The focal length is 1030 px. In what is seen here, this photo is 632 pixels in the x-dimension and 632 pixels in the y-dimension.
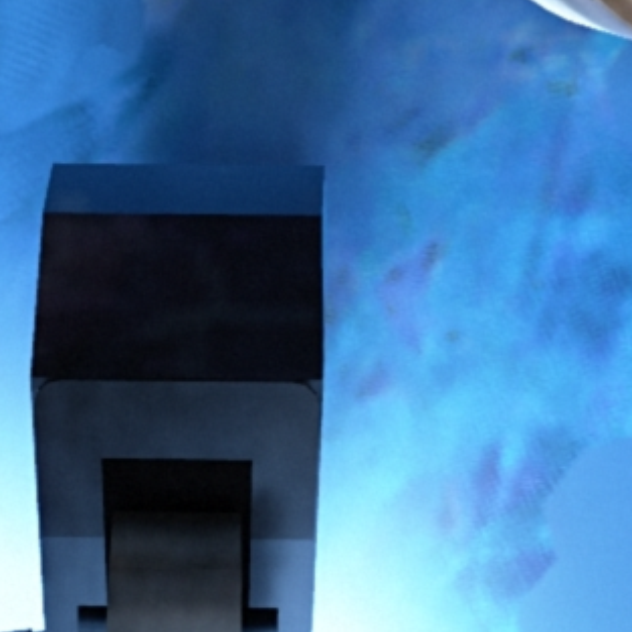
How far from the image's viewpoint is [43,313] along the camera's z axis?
15.1 cm

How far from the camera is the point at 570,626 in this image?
0.282 meters

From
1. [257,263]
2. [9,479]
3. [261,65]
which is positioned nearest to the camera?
[257,263]

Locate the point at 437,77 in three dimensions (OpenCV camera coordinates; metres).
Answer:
(0.026, -0.051, 0.220)

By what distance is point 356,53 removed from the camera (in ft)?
0.708

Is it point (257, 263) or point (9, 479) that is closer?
point (257, 263)

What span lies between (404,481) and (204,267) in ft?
0.392

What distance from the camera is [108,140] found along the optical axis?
0.218m

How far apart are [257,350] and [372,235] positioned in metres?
0.087

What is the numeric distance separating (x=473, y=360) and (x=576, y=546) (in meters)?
0.057

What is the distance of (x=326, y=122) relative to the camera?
22.1 centimetres

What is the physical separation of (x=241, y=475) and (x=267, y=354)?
1.9 cm

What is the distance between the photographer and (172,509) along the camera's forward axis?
0.520 feet

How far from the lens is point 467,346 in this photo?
9.72 inches

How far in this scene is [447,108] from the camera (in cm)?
22.3

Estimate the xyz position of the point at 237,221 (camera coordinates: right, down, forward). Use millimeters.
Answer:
(-12, -15, 160)

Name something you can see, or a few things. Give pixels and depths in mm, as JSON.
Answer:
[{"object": "black tape dispenser", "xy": [204, 360], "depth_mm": 151}]
